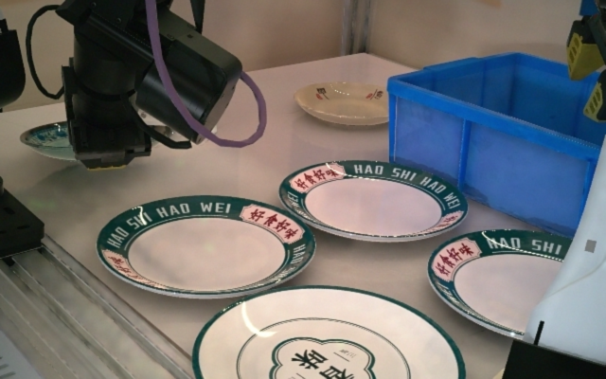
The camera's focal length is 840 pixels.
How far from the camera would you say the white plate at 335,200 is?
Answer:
~82.7 cm
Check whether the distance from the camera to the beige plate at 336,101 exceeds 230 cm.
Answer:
no
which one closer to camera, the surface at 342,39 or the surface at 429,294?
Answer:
the surface at 429,294
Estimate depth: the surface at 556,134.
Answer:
~75.7 cm
